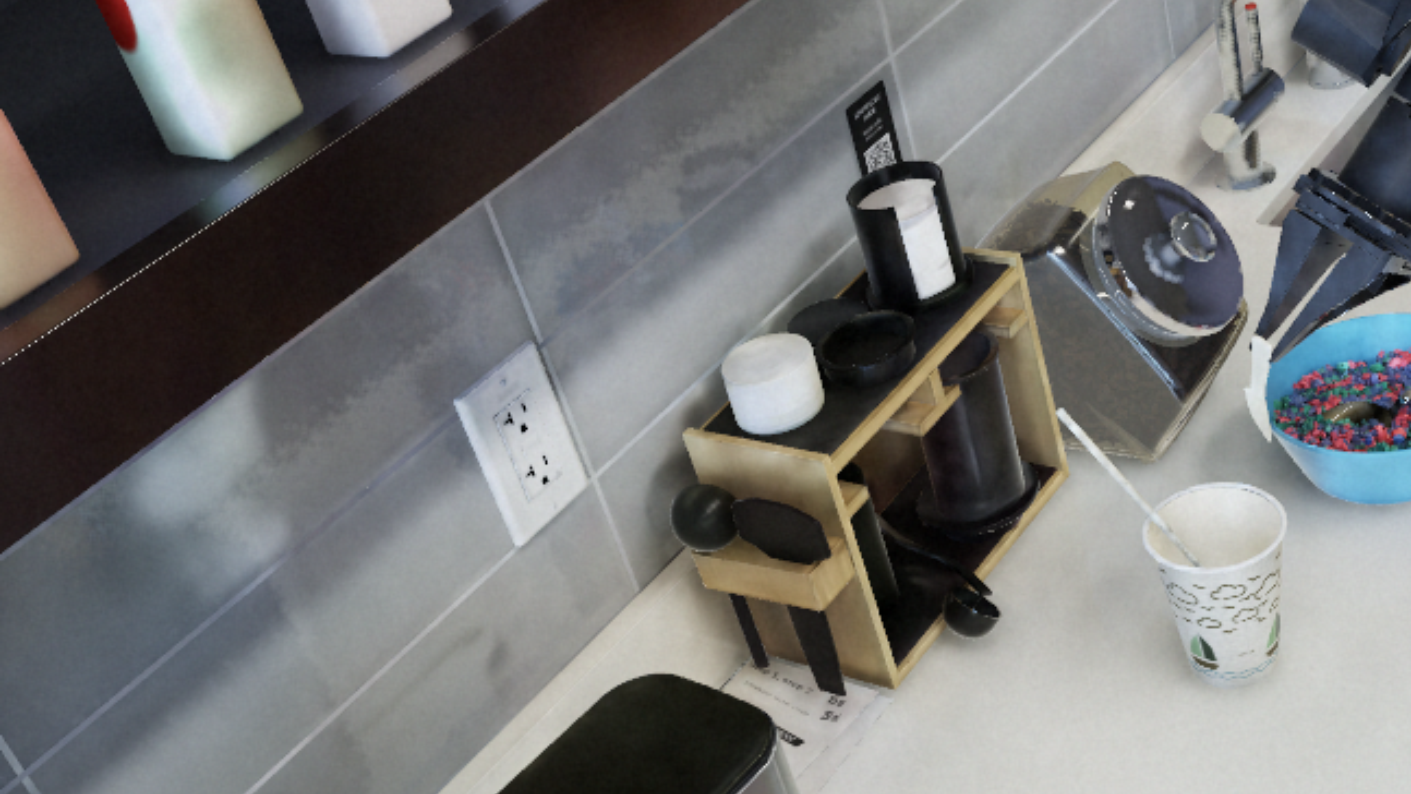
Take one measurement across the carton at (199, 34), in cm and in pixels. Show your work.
Physical span ~ 4.7 cm
Endpoints: (129, 69), (258, 6)
Span in the image = sqrt((258 - 129)**2 + (69 - 6)**2) = 144 px
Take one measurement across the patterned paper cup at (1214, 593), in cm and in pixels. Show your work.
Physical span ~ 13.2 cm
Endpoints: (1214, 482), (1214, 687)
Span in the image = 687 - 482 = 205 px
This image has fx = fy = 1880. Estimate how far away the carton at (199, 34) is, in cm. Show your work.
Distance = focal length * physical span / span in the image = 1880 * 4.7 / 144 = 61.4 cm
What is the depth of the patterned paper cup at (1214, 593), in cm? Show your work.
Distance = focal length * physical span / span in the image = 1880 * 13.2 / 205 = 121.1 cm
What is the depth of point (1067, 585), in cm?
133.9
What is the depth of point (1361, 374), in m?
1.404
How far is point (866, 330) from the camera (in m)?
1.295
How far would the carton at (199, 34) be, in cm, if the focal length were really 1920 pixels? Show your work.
Distance = focal length * physical span / span in the image = 1920 * 4.7 / 144 = 62.7 cm
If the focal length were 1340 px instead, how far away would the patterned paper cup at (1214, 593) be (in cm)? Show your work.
Distance = focal length * physical span / span in the image = 1340 * 13.2 / 205 = 86.3 cm
